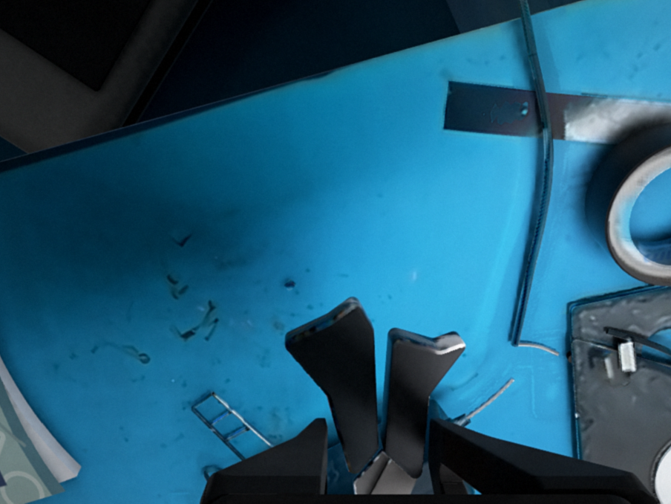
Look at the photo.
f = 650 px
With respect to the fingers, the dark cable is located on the right.
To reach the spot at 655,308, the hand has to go right.
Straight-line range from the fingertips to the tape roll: 12 cm.
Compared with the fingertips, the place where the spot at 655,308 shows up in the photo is higher.
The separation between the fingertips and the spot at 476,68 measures 13 cm.
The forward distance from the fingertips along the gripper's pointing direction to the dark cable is 5 cm.
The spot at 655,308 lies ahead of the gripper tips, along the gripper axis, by 6 cm.
